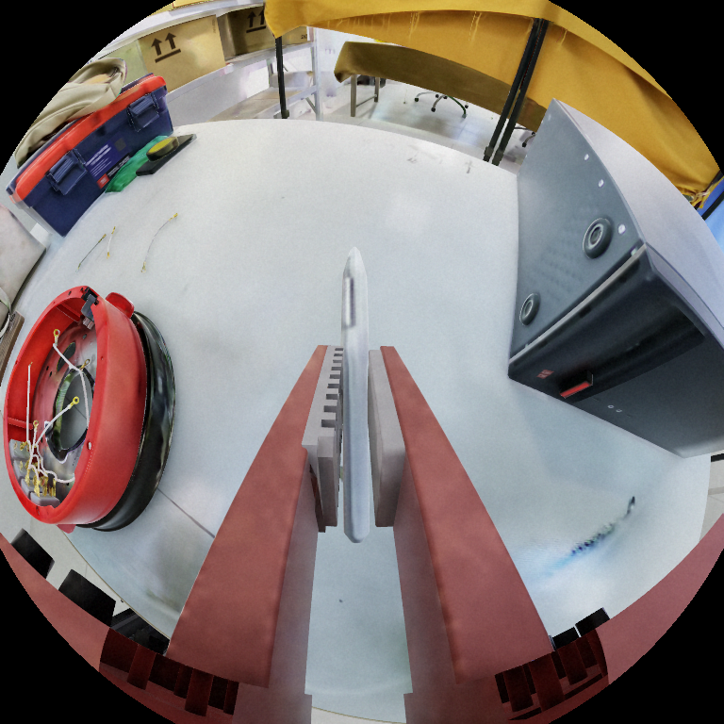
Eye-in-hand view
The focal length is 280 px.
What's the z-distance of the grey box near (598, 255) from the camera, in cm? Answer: 12
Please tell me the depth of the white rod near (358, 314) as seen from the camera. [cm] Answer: 8
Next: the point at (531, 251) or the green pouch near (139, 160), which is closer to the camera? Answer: point at (531, 251)
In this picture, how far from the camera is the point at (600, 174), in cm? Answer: 11
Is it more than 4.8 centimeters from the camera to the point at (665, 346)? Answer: yes
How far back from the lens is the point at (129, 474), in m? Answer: 0.15
